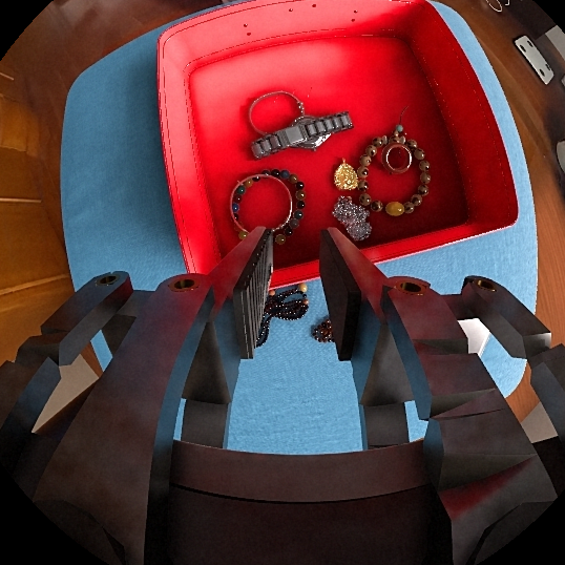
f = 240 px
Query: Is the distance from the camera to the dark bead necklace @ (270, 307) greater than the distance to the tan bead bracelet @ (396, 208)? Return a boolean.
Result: True
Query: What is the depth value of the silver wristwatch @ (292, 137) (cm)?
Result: Around 16.9 cm.
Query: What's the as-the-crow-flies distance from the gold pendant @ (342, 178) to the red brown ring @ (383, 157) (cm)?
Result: Around 4.1 cm.
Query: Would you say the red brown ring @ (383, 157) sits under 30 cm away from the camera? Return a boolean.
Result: True
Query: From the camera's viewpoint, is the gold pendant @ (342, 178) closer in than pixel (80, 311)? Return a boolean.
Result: False
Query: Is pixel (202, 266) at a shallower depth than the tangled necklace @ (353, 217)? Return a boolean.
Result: True
